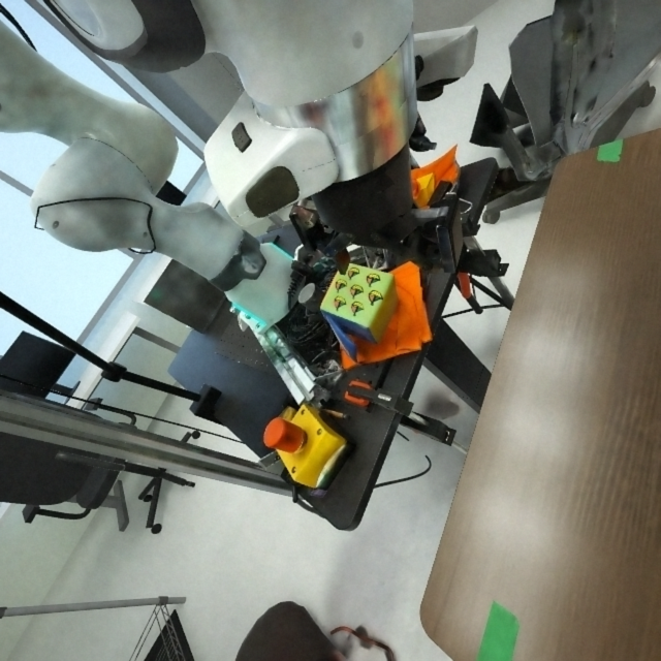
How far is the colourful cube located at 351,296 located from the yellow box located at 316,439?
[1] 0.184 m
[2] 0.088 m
1
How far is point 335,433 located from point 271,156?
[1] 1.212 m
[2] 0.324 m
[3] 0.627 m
2
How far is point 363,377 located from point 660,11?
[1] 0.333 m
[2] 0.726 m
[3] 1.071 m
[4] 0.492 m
3
